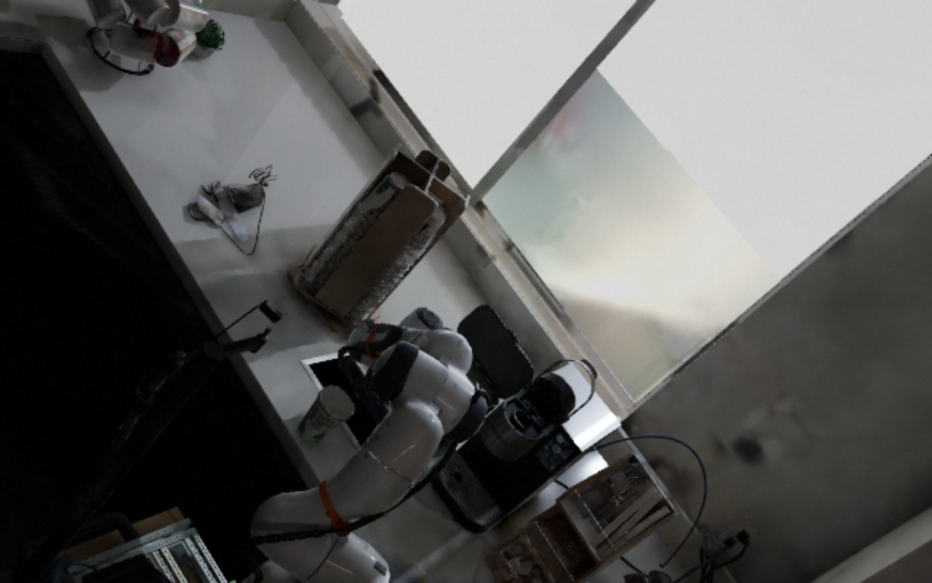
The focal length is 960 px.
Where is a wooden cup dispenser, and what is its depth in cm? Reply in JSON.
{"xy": [417, 194], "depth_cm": 225.9}
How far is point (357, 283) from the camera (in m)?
2.418
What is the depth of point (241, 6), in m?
3.252
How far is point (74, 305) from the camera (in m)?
2.605
